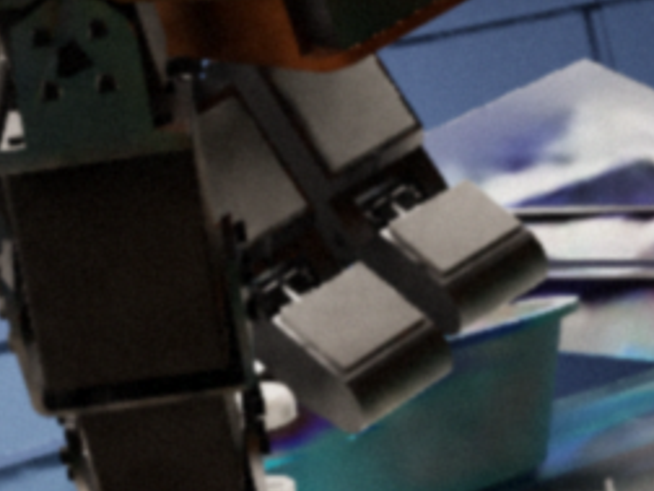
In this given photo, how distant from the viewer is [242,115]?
0.57 m

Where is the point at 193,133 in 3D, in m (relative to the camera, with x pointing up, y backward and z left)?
(0.019, -0.415, 0.023)

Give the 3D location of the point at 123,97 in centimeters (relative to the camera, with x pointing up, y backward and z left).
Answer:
(2.5, -39.7, 3.4)

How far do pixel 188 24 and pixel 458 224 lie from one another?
15.1 cm

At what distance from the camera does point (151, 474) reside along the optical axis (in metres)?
0.46

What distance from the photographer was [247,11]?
0.41 meters

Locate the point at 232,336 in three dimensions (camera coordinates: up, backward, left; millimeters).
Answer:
(-17, -445, 18)

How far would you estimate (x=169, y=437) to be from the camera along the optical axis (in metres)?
0.45

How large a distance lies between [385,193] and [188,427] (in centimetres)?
15.2

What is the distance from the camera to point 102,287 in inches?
16.40

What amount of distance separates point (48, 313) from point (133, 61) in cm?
5.1

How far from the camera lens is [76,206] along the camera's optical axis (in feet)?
1.35

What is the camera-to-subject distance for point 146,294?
418 millimetres

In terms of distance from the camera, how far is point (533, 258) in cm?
56.6

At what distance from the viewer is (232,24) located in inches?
16.49
